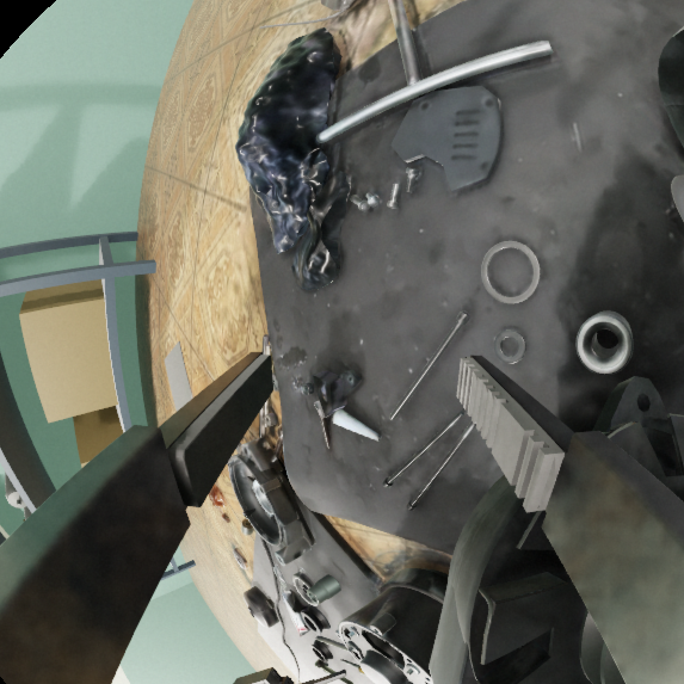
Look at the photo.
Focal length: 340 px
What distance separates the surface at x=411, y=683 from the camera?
162 mm
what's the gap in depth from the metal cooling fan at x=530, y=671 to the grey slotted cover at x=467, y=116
115 mm
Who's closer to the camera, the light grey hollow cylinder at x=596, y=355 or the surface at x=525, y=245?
the light grey hollow cylinder at x=596, y=355
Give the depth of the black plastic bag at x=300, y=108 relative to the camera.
246 mm
